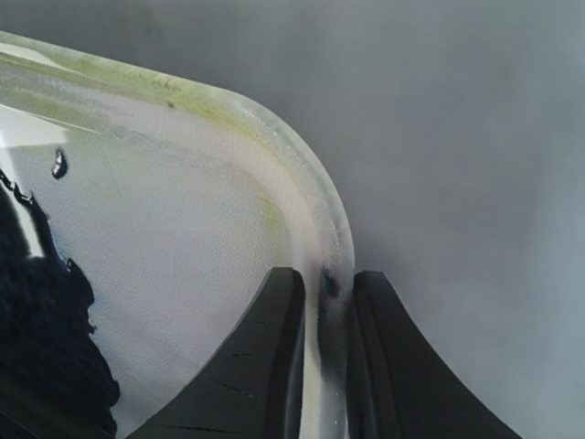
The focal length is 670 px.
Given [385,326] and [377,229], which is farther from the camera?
[377,229]

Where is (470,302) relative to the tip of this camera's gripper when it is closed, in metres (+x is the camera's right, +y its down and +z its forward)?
(0.035, 0.002, 0.035)

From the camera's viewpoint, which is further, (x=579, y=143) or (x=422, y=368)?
(x=579, y=143)

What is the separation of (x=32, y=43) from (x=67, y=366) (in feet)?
0.342

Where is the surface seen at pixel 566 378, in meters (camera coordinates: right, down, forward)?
(0.062, 0.036, 0.152)

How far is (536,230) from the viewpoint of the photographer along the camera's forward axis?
140 millimetres

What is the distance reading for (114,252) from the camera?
0.536 ft

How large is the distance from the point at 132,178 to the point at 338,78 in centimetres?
5.1

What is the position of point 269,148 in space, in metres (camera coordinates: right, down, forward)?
(-0.004, -0.011, 0.109)

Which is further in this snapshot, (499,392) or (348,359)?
(499,392)

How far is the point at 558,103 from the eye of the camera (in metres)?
0.127

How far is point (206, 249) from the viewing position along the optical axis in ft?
0.471

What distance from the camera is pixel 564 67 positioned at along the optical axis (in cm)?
12.3

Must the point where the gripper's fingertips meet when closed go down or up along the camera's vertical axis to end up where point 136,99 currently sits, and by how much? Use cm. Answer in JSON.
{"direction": "up", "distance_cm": 3.9}

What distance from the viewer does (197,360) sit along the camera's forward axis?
16.2 cm

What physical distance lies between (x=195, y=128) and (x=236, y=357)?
0.161 ft

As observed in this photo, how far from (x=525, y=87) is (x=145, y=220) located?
0.085 metres

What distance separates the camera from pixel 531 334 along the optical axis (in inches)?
5.99

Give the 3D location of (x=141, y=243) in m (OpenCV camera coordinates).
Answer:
(-0.035, 0.006, 0.156)

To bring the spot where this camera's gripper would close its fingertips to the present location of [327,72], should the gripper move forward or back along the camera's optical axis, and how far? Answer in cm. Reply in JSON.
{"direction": "forward", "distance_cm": 2.9}

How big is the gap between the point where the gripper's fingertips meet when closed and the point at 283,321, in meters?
0.026

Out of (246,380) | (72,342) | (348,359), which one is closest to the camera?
(246,380)

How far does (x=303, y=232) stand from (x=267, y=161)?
1.4 cm

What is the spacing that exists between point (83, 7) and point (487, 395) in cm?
14.8

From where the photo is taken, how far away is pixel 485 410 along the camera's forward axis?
78mm

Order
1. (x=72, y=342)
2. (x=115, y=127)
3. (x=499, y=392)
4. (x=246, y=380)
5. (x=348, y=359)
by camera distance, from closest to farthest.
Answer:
(x=246, y=380), (x=348, y=359), (x=115, y=127), (x=499, y=392), (x=72, y=342)

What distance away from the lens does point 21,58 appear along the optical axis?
0.138 m
